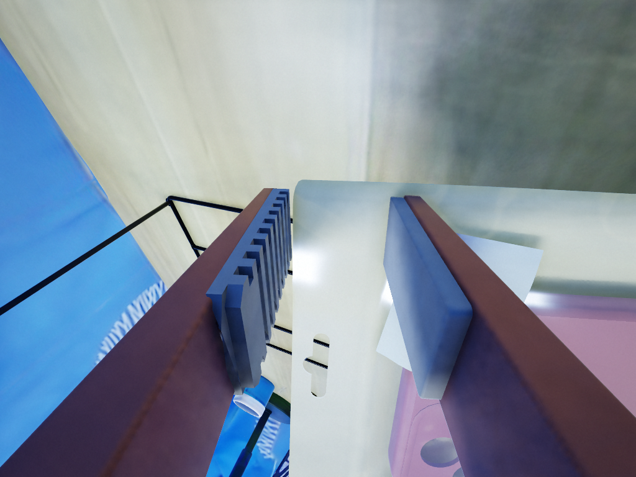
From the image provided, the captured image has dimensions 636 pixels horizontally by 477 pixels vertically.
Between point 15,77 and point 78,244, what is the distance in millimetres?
167

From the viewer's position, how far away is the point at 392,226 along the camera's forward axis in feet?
0.21

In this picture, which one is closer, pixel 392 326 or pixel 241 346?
pixel 241 346

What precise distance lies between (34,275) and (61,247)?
0.116 ft

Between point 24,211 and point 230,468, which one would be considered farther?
point 230,468

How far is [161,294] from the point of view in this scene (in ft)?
1.45

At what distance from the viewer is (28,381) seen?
0.968 feet

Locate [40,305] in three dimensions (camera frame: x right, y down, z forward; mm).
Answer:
(-297, 71, 291)

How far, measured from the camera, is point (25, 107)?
0.841 ft

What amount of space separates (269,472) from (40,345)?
56.2 centimetres

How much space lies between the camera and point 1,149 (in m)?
0.24

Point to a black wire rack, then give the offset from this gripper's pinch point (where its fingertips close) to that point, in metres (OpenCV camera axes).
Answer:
(23, 296), offset (-0.209, 0.044, 0.116)

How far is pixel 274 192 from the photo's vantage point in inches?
2.56

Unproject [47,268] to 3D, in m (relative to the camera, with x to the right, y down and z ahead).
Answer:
(-0.290, 0.032, 0.292)

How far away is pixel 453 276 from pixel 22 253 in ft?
1.28

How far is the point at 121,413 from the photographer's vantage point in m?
0.02

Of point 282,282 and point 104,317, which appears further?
point 104,317

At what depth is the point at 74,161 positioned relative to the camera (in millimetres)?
288
